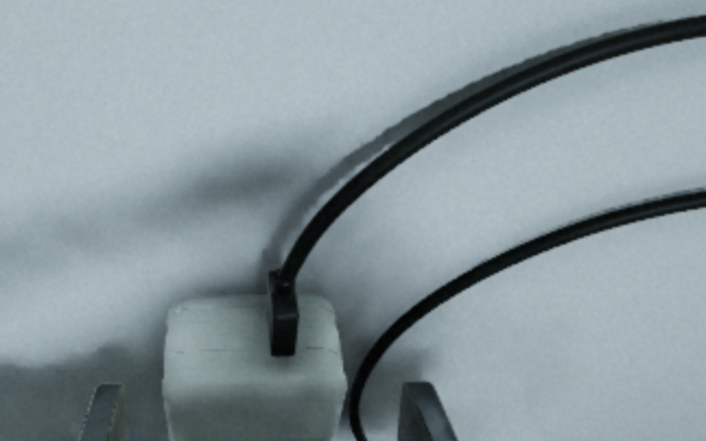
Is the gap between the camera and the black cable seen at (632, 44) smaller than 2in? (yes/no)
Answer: No.
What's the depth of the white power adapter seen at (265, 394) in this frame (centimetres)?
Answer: 14cm.
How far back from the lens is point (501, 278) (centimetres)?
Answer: 17cm.
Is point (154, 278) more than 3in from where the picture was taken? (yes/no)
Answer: Yes.
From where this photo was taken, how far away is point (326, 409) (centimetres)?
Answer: 15cm.
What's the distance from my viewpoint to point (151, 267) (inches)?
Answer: 6in.
